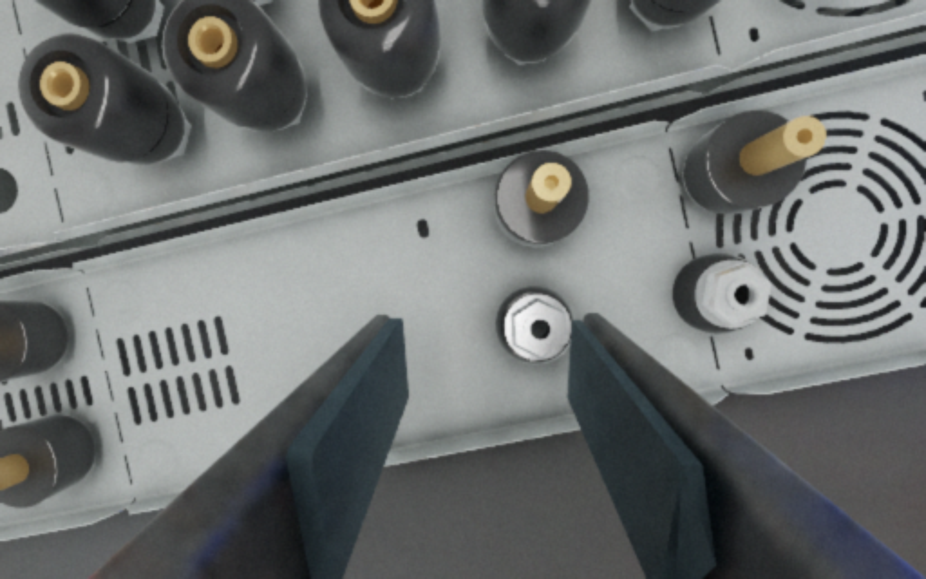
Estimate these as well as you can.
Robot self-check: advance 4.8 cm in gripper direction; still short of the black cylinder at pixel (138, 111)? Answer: No
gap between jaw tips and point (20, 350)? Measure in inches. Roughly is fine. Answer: 7
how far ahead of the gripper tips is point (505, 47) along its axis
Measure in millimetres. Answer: 45
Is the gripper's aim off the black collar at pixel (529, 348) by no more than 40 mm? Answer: Yes
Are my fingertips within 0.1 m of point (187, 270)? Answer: No
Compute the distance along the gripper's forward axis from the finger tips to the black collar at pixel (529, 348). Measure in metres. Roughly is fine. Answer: 0.03
